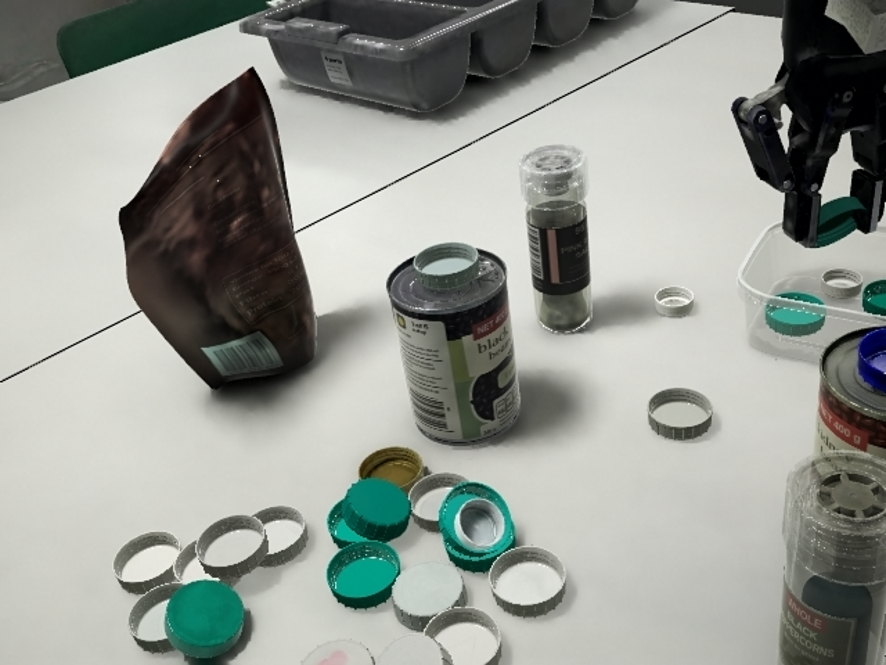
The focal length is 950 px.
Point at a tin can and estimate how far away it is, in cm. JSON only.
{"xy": [481, 405], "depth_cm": 59.6}
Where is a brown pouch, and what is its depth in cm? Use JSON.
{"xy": [240, 279], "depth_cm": 67.3}
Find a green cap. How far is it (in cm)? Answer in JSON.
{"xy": [374, 516], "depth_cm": 53.7}
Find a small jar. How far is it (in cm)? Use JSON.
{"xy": [553, 255], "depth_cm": 66.6}
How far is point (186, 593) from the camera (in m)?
0.51
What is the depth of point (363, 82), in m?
1.13
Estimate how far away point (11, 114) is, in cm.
134.9
